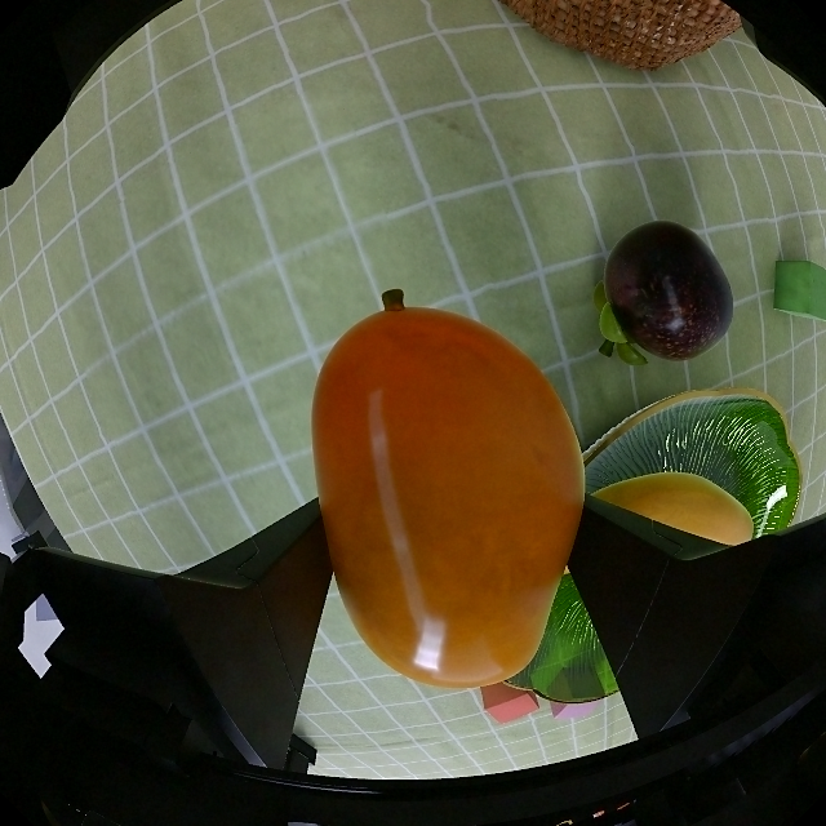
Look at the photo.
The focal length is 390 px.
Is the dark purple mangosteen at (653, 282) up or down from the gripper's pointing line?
Up

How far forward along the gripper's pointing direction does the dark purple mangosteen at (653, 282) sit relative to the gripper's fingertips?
3.3 cm

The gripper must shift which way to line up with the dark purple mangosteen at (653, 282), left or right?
Right

